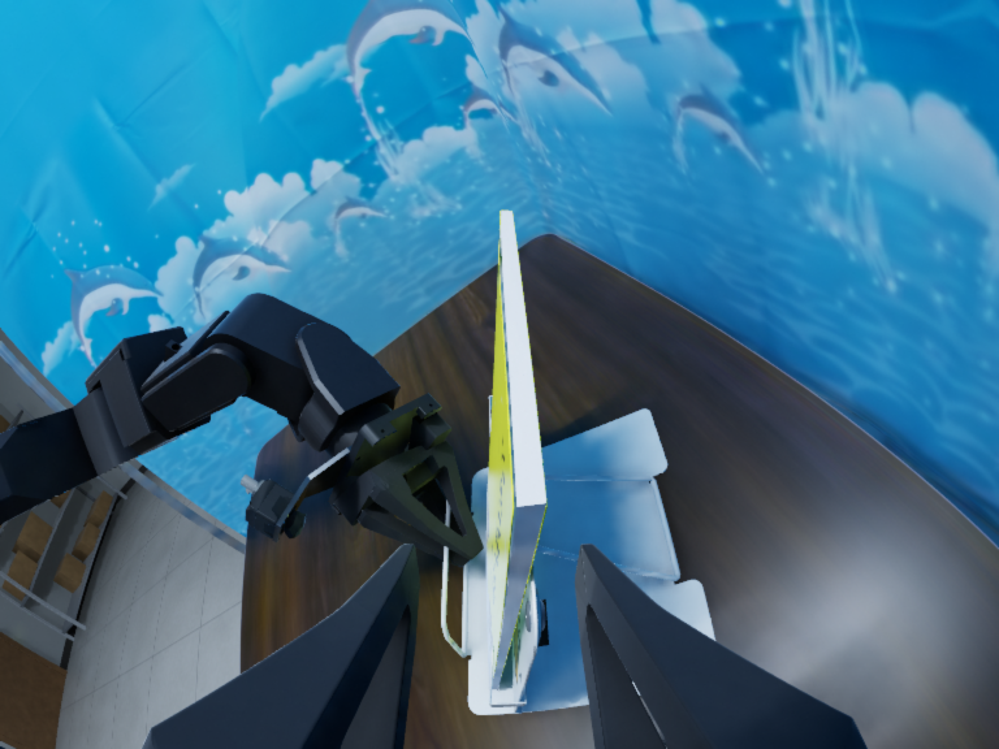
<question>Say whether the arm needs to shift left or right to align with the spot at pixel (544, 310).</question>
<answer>Going by the photo, right.</answer>
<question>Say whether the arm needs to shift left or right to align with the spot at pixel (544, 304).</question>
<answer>Going by the photo, right.</answer>
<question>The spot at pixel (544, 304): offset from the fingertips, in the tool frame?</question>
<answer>It's 60 mm right, 38 mm down and 433 mm forward.</answer>
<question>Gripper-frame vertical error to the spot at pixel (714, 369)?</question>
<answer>The up/down offset of the spot at pixel (714, 369) from the tool axis, in gripper coordinates, is 39 mm down.</answer>
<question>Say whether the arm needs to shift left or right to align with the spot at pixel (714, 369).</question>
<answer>Going by the photo, right.</answer>
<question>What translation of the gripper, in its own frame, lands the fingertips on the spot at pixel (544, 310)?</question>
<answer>Using the gripper's own axes, the move from the fingertips to the spot at pixel (544, 310) is 59 mm right, 42 mm down and 423 mm forward.</answer>
